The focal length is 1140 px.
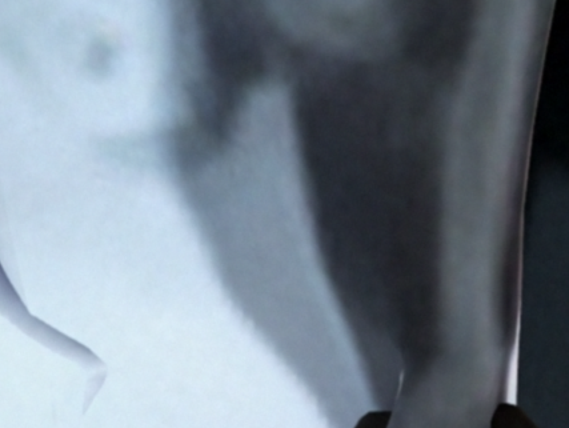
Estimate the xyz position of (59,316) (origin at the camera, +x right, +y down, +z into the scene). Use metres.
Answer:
(-0.033, 0.015, 0.173)

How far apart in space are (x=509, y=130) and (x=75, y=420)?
0.333ft

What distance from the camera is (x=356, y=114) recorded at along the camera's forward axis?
115 millimetres

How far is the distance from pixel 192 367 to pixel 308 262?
0.136 ft

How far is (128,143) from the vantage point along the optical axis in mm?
147

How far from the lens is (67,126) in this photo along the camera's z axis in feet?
0.508

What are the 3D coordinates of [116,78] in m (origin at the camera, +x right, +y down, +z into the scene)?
(-0.021, -0.017, 0.145)

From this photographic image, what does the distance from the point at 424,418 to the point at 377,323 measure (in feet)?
0.040

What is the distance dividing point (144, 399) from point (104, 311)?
0.015 meters

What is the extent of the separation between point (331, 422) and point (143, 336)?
0.137 feet

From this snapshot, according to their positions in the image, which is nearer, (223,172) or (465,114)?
(465,114)

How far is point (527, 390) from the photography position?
184 millimetres

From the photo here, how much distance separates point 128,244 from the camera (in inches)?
6.12

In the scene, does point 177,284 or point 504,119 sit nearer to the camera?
point 504,119

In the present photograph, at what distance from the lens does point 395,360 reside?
0.358 ft

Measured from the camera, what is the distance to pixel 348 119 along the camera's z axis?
116mm

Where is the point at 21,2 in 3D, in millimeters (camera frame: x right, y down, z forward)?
(-34, -28, 152)

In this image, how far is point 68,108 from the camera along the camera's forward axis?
0.153 m

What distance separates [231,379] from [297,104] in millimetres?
45

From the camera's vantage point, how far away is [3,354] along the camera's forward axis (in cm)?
18.9
